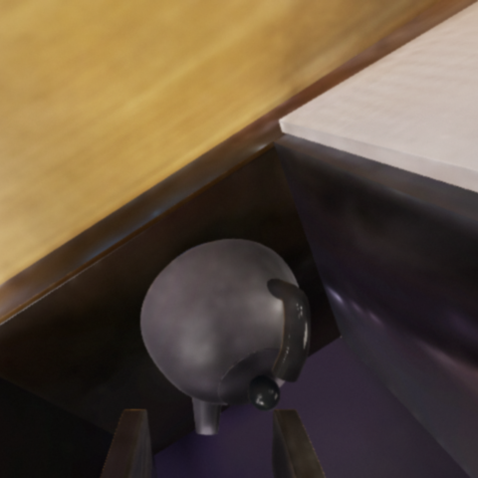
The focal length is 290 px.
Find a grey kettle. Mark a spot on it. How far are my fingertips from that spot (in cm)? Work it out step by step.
Where the fingertips would meet: at (209, 433), depth ≈ 9.1 cm
Grey kettle: at (246, 302), depth ≈ 17.2 cm
Forward = object depth − fingertip depth = 17.2 − 9.1 = 8.1 cm
Right of the fingertips ≈ 2.4 cm
Down from the fingertips ≈ -2.4 cm
Distance = √(forward² + right² + down²) = √(8.1² + 2.4² + (-2.4)²) = 8.8 cm
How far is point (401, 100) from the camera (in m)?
0.155
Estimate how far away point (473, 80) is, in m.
0.140
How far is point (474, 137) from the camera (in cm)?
11.1
